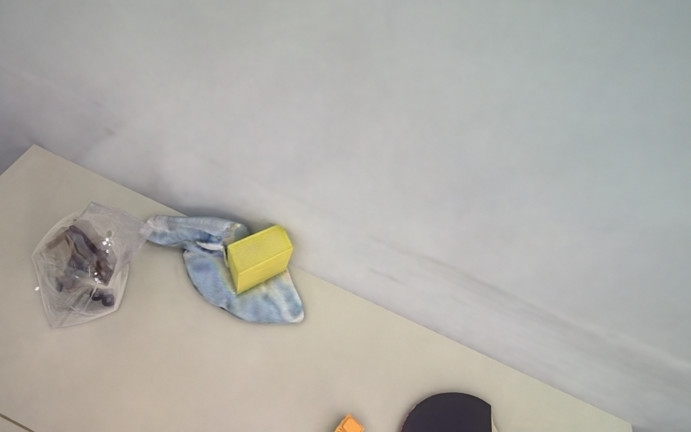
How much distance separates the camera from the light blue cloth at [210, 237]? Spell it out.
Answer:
eighty-two centimetres
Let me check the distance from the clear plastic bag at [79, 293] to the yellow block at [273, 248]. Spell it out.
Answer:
twenty-nine centimetres
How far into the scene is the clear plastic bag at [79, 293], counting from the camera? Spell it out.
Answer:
sixty-nine centimetres
